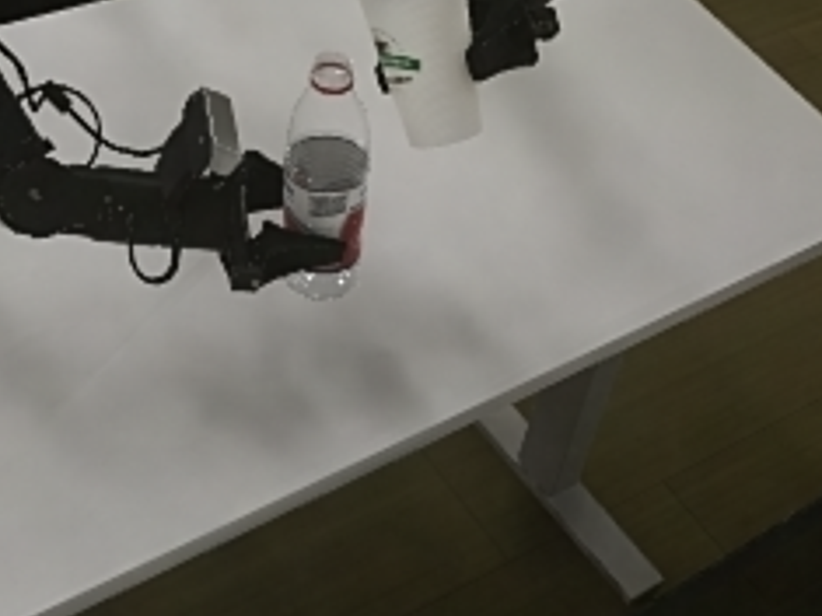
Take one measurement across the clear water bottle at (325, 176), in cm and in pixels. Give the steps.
Real size: about 6.2 cm
Edges: (284, 176), (367, 176)
Size in the image = 367 - 284 = 83 px
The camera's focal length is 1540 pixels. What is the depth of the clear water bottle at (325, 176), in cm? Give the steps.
Distance = focal length * real size / size in the image = 1540 * 6.2 / 83 = 115.0 cm
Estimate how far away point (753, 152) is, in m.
1.625
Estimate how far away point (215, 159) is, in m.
1.113
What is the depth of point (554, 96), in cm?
160.3
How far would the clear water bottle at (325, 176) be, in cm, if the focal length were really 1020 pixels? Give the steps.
Distance = focal length * real size / size in the image = 1020 * 6.2 / 83 = 76.2 cm
